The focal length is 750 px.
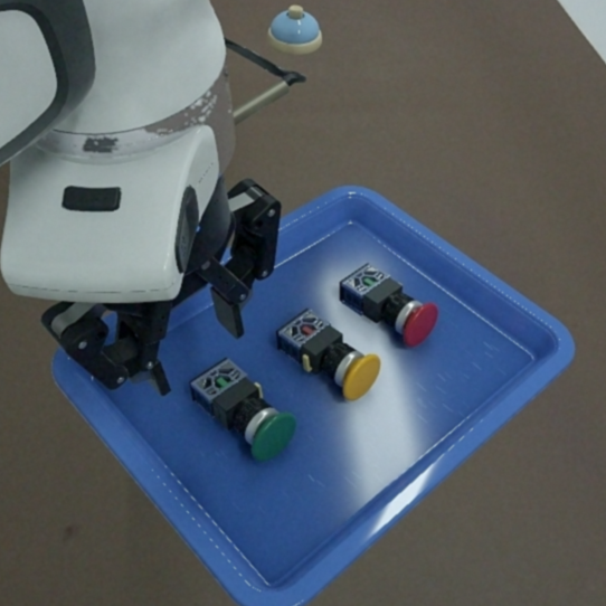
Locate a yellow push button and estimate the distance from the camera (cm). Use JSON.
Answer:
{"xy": [324, 351], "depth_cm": 56.6}

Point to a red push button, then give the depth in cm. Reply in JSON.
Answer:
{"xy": [365, 292], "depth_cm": 60.7}

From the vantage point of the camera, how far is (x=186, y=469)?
20.63 inches

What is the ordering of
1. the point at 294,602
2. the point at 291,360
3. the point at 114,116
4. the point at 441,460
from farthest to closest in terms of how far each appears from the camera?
the point at 291,360, the point at 441,460, the point at 294,602, the point at 114,116

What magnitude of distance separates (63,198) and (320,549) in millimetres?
310

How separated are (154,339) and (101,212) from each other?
14.2 cm

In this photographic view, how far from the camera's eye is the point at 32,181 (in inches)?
10.90

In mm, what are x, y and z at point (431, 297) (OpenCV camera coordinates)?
(110, -4, 643)

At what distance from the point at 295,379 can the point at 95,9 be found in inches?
15.24

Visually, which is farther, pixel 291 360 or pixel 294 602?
pixel 291 360

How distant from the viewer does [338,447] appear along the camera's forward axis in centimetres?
54.1

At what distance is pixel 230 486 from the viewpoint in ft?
1.695

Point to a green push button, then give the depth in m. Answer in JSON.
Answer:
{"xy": [225, 396], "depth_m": 0.533}

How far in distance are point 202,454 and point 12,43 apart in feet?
1.233

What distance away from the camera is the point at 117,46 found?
0.793 feet

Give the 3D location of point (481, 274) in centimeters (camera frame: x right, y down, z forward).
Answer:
(15.0, -2.4, 63.1)

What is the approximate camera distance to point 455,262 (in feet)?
2.105

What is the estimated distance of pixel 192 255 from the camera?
1.139 feet

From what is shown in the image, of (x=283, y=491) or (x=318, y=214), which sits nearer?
(x=283, y=491)

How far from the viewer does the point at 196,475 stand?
1.709 ft
